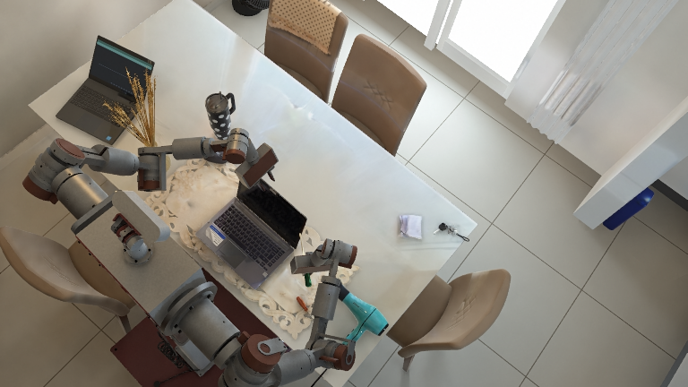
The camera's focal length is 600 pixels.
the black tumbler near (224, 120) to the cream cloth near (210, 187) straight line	0.29 m
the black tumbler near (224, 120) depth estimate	2.50 m
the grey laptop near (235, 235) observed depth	2.46 m
